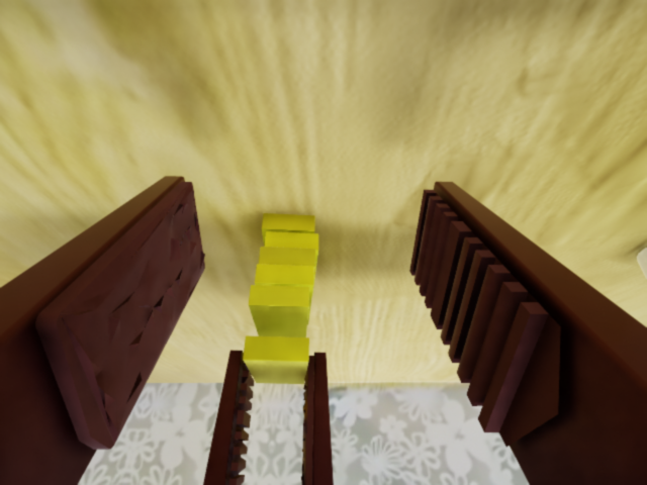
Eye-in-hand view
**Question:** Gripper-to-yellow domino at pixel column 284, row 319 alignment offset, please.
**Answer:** Left: 0.4in, then down: 2.0in.

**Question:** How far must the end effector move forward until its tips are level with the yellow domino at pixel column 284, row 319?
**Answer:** Roughly 1.2in.

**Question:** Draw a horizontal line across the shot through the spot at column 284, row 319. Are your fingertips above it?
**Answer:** Yes.

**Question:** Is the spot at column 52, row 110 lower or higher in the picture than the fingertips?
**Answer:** Higher.

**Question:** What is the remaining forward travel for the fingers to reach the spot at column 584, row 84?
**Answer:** Roughly 0.9in.

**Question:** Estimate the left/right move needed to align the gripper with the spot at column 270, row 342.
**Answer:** Left: 0.5in.

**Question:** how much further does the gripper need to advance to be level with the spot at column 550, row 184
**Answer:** Roughly 1.7in.

